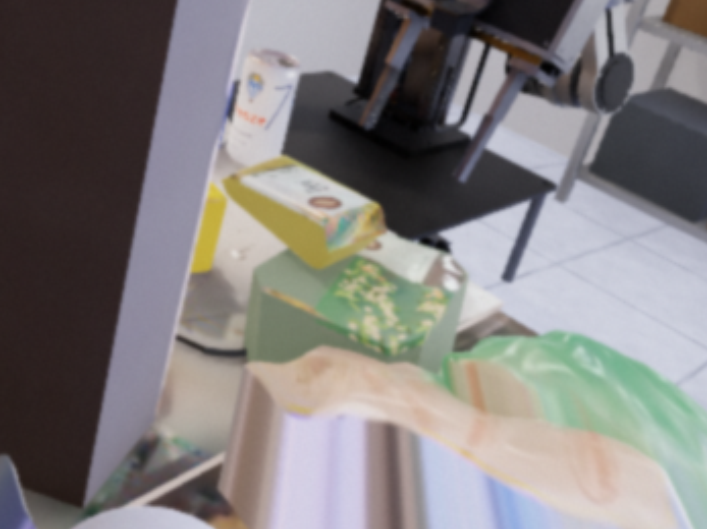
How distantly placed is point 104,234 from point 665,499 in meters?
0.324

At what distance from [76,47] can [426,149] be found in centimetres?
108.2

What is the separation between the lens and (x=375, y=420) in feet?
1.796

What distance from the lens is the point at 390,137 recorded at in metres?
1.436

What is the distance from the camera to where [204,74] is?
1.428 ft

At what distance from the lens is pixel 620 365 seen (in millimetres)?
627

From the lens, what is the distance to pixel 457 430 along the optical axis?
1.807 ft

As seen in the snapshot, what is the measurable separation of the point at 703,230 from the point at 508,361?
1.896 m

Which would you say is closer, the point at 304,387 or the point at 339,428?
the point at 339,428

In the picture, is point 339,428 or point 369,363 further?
point 369,363

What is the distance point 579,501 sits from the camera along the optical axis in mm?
499

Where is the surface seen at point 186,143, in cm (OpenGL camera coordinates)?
(-8.1, 5.9, -44.7)

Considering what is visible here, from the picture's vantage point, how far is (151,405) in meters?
0.567

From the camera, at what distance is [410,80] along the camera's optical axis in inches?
57.62

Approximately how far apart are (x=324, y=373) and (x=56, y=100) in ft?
0.872

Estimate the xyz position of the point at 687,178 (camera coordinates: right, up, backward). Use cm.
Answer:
(84.3, 21.9, -235.3)

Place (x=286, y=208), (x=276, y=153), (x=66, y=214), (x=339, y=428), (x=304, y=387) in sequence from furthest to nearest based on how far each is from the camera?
(x=276, y=153) > (x=286, y=208) > (x=304, y=387) > (x=339, y=428) > (x=66, y=214)
